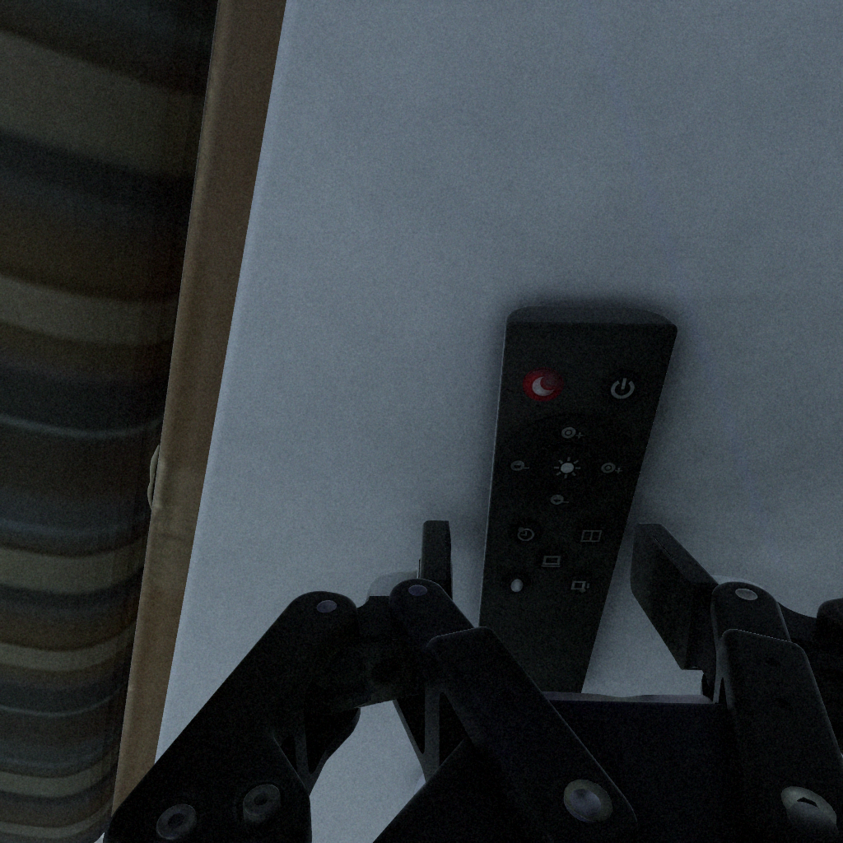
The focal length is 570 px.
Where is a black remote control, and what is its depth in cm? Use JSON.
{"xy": [598, 374], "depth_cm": 13.1}
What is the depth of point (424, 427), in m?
0.157
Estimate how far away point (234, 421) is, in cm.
15.8
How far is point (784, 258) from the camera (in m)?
0.130
